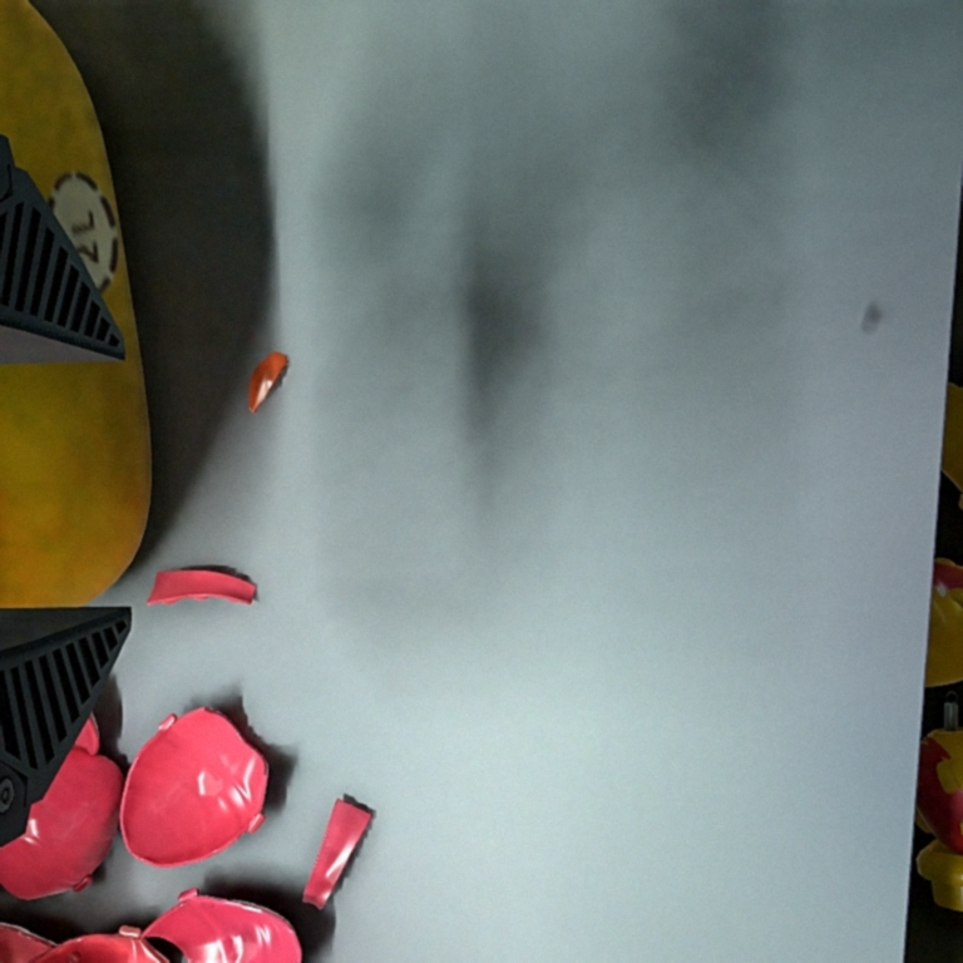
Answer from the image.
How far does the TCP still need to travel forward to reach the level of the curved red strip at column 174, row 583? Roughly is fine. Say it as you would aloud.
Four inches
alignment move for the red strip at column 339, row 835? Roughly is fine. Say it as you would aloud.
One inch to the right and four inches down
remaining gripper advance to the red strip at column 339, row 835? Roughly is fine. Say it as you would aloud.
Three inches
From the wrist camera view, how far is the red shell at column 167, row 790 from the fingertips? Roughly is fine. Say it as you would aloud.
Five inches
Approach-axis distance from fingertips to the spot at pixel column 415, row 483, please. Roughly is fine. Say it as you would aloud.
Three inches
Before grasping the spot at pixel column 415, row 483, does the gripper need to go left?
No
